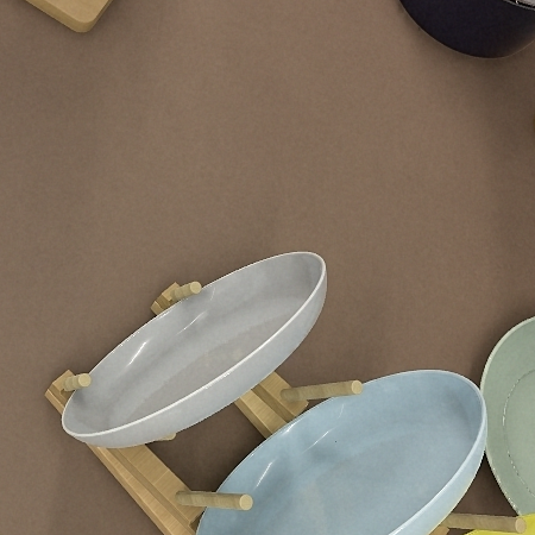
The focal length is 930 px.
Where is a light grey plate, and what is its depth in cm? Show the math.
Position in the image: (275, 295)
Opposite edges: (75, 438), (326, 271)
Apparent span = √((326 - 75)² + (438 - 271)²) = 301 px
Real span ≈ 17.6 cm
Distance from the camera = focal length × real span / apparent span = 930 × 17.6 / 301 = 54.4 cm
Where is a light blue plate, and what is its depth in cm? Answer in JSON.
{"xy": [319, 495], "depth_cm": 55.1}
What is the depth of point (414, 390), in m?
0.572
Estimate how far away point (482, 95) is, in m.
0.854
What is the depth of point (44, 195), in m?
0.683
